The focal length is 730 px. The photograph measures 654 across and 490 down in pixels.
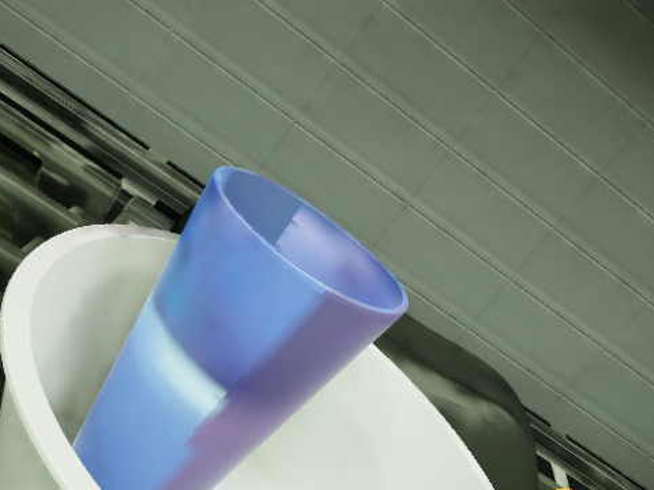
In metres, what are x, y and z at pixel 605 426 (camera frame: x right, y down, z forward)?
(0.222, 0.145, 0.568)

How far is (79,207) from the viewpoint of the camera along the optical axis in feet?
1.336

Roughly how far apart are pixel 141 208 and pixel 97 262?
0.632ft

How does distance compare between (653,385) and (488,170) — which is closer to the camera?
(488,170)

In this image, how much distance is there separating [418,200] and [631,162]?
153 millimetres

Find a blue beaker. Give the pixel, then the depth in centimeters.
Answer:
[194, 388], 19.6 centimeters

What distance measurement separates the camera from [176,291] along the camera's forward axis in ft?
0.646

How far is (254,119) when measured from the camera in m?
0.491

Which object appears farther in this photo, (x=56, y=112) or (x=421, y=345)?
(x=56, y=112)

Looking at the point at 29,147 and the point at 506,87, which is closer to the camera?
the point at 29,147

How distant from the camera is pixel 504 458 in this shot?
357mm

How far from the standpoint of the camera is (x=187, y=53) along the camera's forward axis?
0.477m

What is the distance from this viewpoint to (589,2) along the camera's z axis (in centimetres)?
46.7

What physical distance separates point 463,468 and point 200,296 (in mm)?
123

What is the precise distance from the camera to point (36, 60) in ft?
1.571

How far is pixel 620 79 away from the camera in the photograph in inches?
19.01

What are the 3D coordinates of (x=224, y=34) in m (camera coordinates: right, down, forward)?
(-0.066, -0.136, 0.474)

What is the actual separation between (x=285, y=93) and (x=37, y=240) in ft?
0.653
